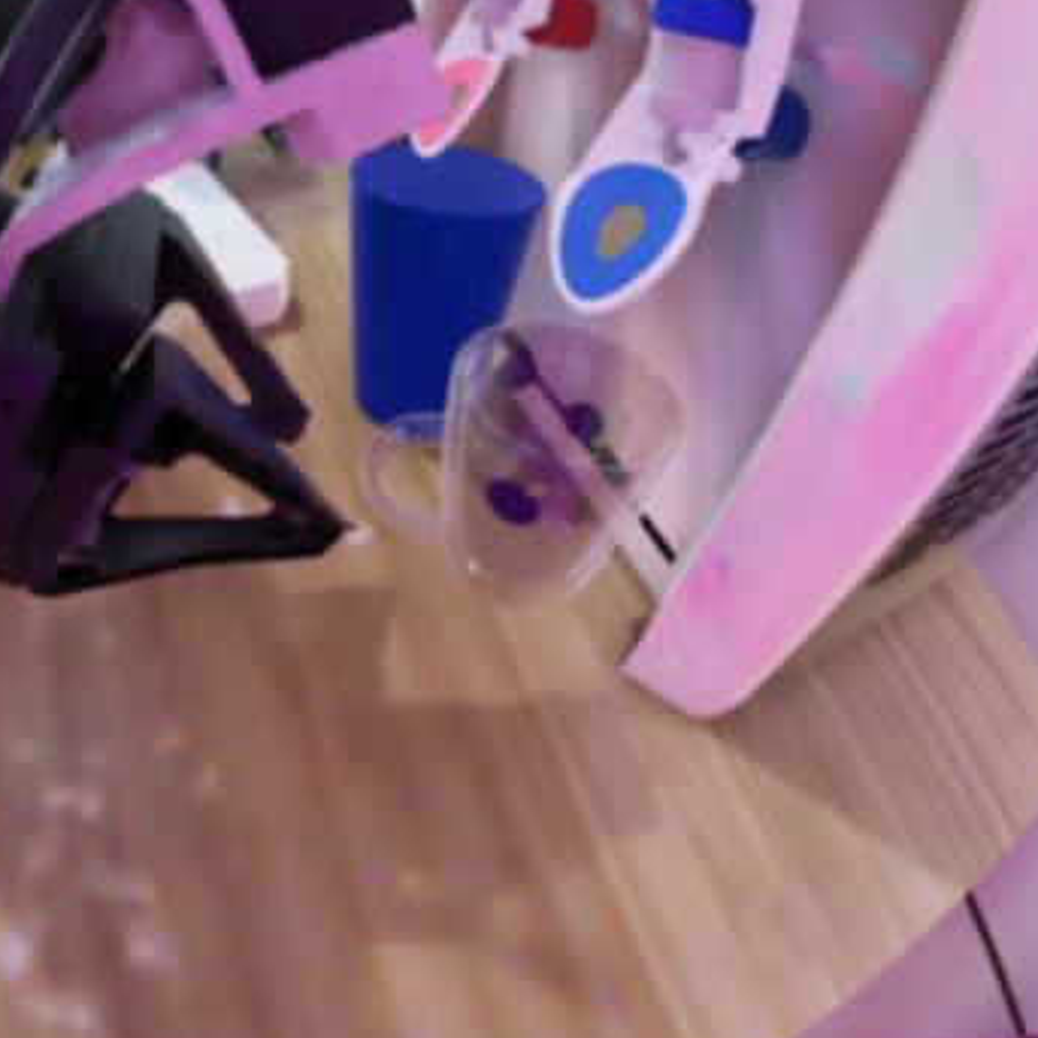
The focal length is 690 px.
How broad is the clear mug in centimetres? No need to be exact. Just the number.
9
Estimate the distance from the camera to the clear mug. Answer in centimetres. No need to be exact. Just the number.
25
